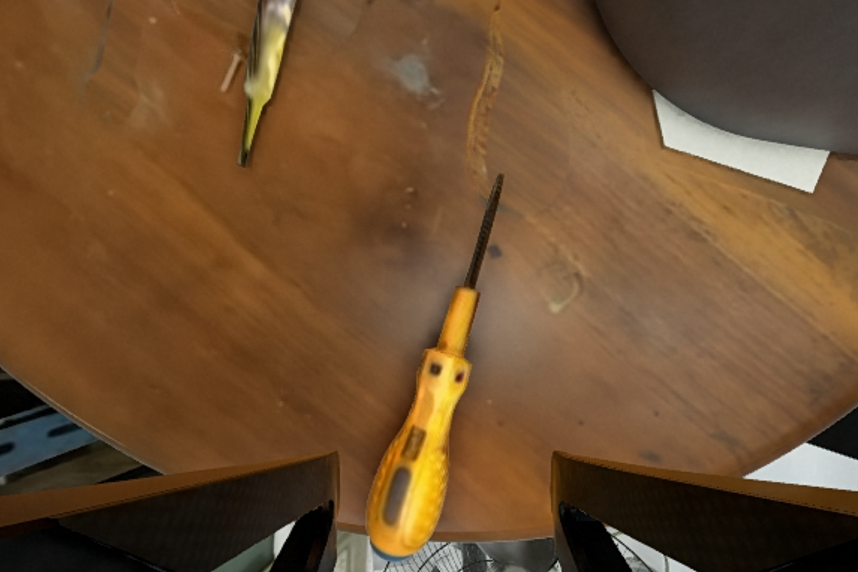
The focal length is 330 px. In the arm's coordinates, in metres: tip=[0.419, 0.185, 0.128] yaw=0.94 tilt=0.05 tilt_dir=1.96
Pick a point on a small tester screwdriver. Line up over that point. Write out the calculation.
Small tester screwdriver: at (262, 68)
Where the gripper would land: (435, 413)
Gap right in the picture ≈ -0.067 m
Gap up in the picture ≈ 0.136 m
Picture right, in the arm's axes = (cos(yaw), sin(yaw)) = (cos(0.94), sin(0.94)) = (0.590, 0.808)
Picture up, in the arm's axes = (-sin(yaw), cos(yaw)) = (-0.808, 0.590)
Move = gap right × picture right + gap up × picture up = -0.067 × (0.590, 0.808) + 0.136 × (-0.808, 0.590) = (-0.149, 0.026) m
Goal = tip + move = (0.419, 0.185) + (-0.149, 0.026) = (0.270, 0.211) m
Distance to move = √((-0.149)² + 0.026²) = 0.151 m
Lined up already (within 0.02 m)? 0.151 ≥ 0.02, so no
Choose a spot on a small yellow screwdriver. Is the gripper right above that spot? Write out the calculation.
Small yellow screwdriver: at (421, 484)
Where the gripper would land: (435, 413)
Gap right in the picture ≈ -0.005 m
Gap up in the picture ≈ -0.025 m
Picture right, in the arm's axes = (cos(yaw), sin(yaw)) = (cos(0.94), sin(0.94)) = (0.590, 0.808)
Picture up, in the arm's axes = (-sin(yaw), cos(yaw)) = (-0.808, 0.590)
Move = gap right × picture right + gap up × picture up = -0.005 × (0.590, 0.808) + (-0.025) × (-0.808, 0.590) = (0.017, -0.019) m
Goal = tip + move = (0.419, 0.185) + (0.017, -0.019) = (0.436, 0.166) m
Distance to move = √(0.017² + (-0.019)²) = 0.025 m
Lined up (within 0.02 m)? 0.025 ≥ 0.02, so no
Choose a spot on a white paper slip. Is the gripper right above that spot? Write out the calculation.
White paper slip: at (700, 137)
Where the gripper would land: (435, 413)
Gap right in the picture ≈ 0.114 m
Gap up in the picture ≈ 0.115 m
Picture right, in the arm's axes = (cos(yaw), sin(yaw)) = (cos(0.94), sin(0.94)) = (0.590, 0.808)
Picture up, in the arm's axes = (-sin(yaw), cos(yaw)) = (-0.808, 0.590)
Move = gap right × picture right + gap up × picture up = 0.114 × (0.590, 0.808) + 0.115 × (-0.808, 0.590) = (-0.026, 0.160) m
Goal = tip + move = (0.419, 0.185) + (-0.026, 0.160) = (0.393, 0.345) m
Distance to move = √((-0.026)² + 0.160²) = 0.162 m
Lined up (within 0.02 m)? 0.162 ≥ 0.02, so no
